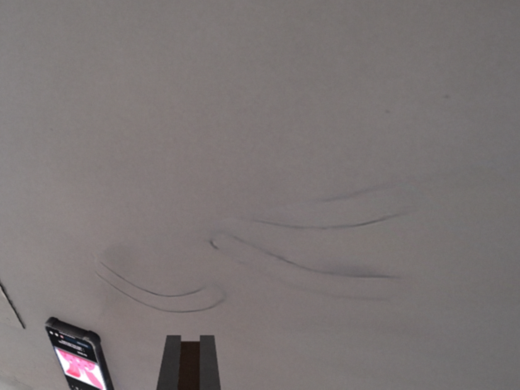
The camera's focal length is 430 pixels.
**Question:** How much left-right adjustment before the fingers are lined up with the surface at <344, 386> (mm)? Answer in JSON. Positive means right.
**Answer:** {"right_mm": 139}

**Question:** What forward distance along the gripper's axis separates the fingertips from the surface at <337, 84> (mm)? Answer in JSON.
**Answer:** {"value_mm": 164}

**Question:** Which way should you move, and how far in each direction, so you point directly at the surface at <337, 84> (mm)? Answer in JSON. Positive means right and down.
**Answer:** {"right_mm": 82, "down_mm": -54}

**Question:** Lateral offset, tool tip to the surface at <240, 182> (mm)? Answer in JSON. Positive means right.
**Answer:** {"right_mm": 31}

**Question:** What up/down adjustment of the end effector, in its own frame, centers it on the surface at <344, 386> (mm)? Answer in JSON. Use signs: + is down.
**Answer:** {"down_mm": 234}

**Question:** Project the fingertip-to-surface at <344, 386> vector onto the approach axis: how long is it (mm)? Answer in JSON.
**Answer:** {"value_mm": 233}

